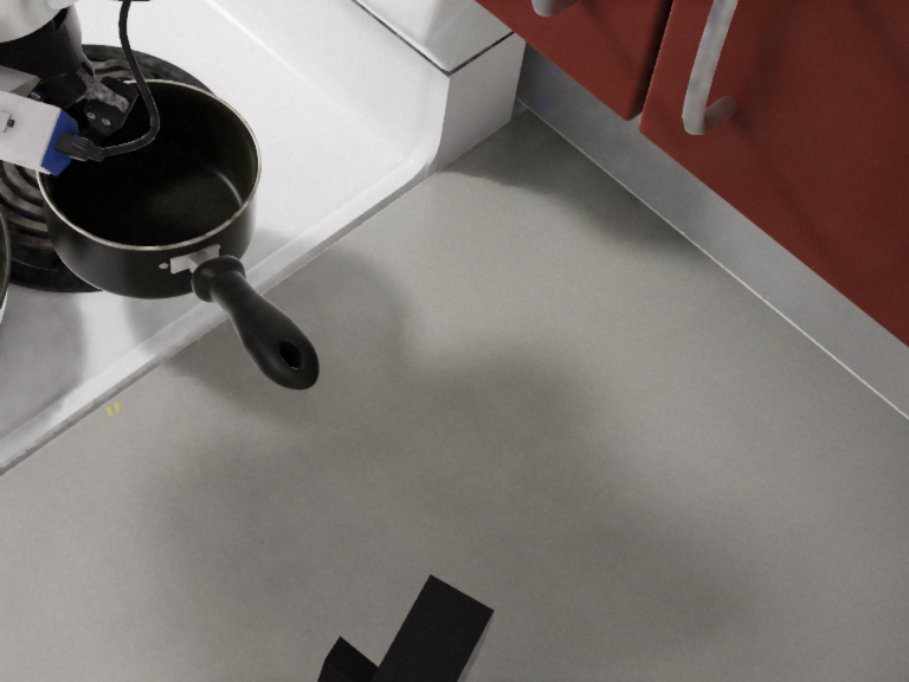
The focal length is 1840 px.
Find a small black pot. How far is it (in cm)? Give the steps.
Location: (200, 230)
Endpoints: (77, 275), (255, 226)
Size in the image = sqrt((255 - 77)**2 + (275 - 226)**2) = 185 px
Actual size ~ 11.7 cm
Depth = focal length * actual size / size in the image = 1840 * 11.7 / 185 = 116.4 cm
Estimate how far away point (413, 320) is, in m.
1.251
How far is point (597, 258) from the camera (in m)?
1.300
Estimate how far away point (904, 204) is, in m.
0.669
